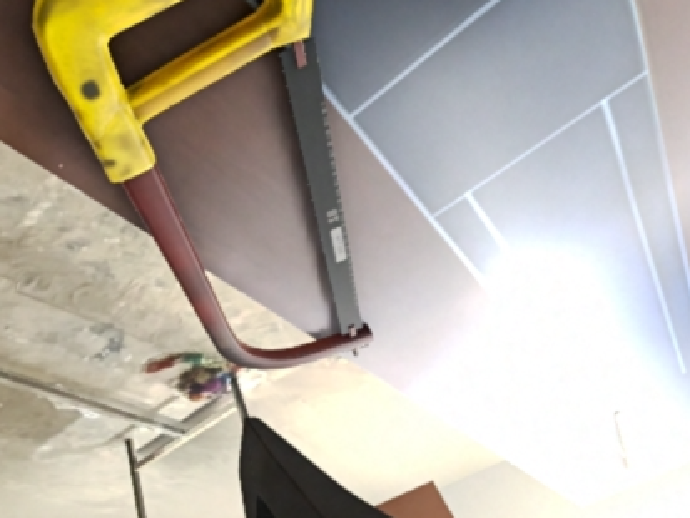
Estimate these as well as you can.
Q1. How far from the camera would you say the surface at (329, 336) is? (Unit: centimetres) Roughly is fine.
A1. 56 centimetres

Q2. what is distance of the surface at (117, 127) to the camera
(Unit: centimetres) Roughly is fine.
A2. 27 centimetres

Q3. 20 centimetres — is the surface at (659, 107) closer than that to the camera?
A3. nope

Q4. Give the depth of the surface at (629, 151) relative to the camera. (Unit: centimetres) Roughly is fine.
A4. 54 centimetres

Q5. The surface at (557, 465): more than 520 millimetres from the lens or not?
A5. yep

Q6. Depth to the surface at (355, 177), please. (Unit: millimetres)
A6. 422 millimetres

